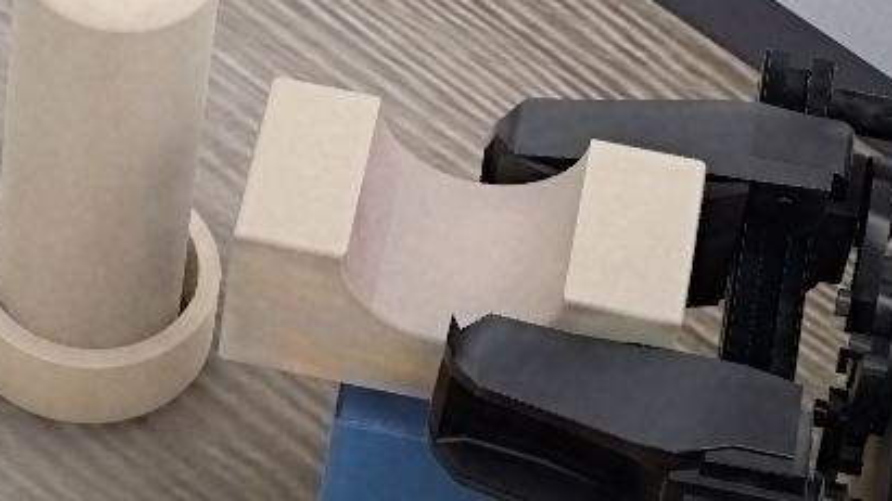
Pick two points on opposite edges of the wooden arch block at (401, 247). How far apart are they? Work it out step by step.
Actual size ≈ 6.2 cm
Opposite edges: (236, 215), (685, 304)
Size in the image = √((685 - 236)² + (304 - 215)²) = 458 px
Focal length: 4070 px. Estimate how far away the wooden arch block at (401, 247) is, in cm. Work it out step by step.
Depth = focal length × actual size / size in the image = 4070 × 6.2 / 458 = 55.1 cm
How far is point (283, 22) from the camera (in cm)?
70.1
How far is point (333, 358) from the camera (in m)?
0.565
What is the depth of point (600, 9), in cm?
71.3
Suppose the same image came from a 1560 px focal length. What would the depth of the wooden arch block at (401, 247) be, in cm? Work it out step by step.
Depth = focal length × actual size / size in the image = 1560 × 6.2 / 458 = 21.1 cm
